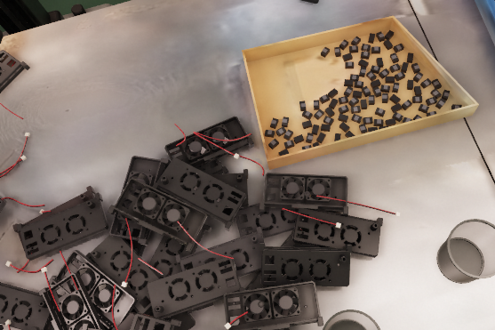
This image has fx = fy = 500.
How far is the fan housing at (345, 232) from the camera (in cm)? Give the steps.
Physical span ≈ 13.7 cm
Endpoints: (294, 226), (379, 237)
Span in pixels = √((379 − 294)² + (237 − 226)²) = 86 px
Depth = focal length × physical span / span in pixels = 500 × 13.7 / 86 = 79.7 cm
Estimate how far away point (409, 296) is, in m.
0.788
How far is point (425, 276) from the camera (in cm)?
79.7
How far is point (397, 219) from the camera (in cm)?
83.1
